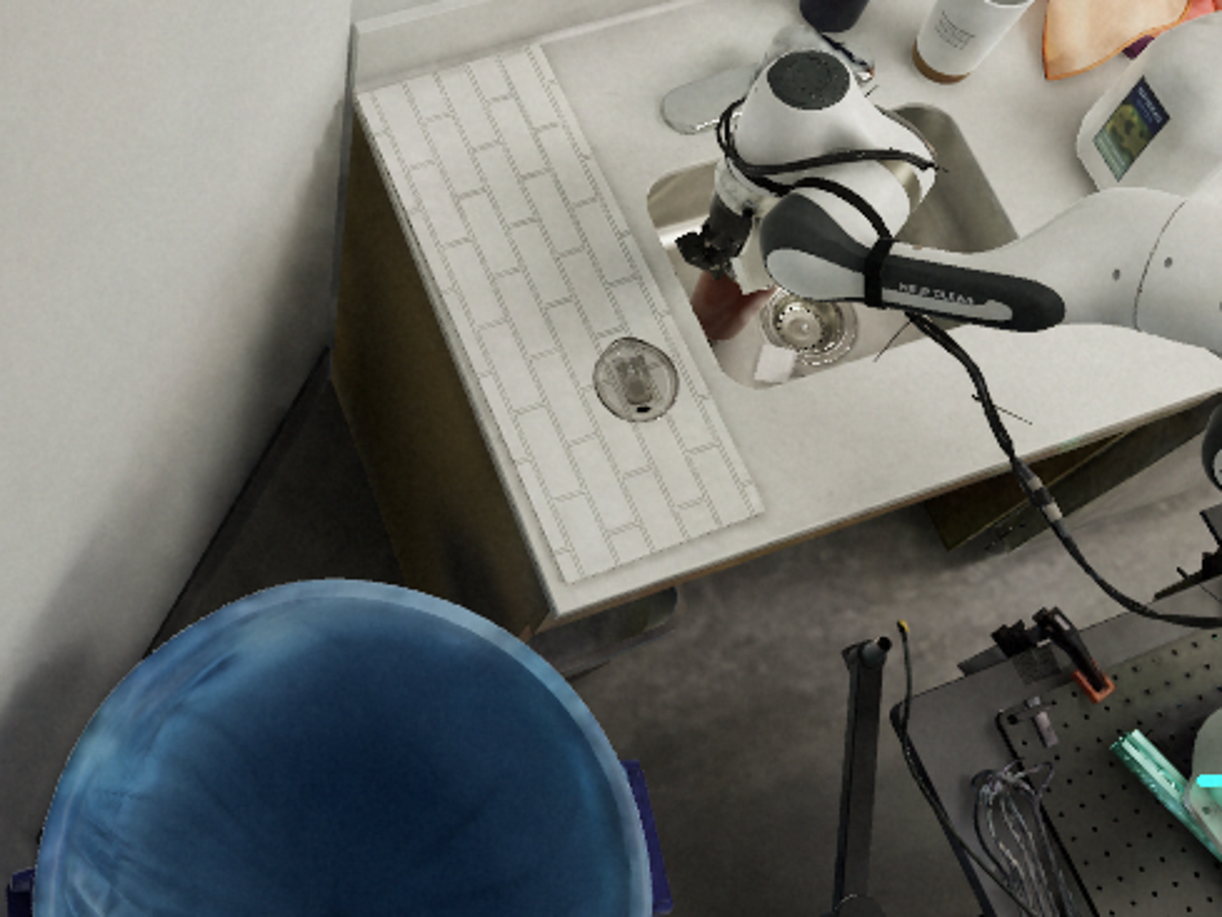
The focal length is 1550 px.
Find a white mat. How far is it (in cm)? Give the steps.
Pixel: (508, 121)
Opposite edges: (457, 65), (666, 549)
Apparent size = √((666 - 457)² + (549 - 65)²) = 527 px
Actual size ≈ 58.1 cm
Distance = focal length × actual size / apparent size = 1550 × 58.1 / 527 = 170.9 cm
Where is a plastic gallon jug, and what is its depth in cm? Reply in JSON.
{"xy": [1198, 128], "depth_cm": 154.8}
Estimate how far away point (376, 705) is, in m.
1.835
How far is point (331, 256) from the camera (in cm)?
208.6
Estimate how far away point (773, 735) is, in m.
2.345
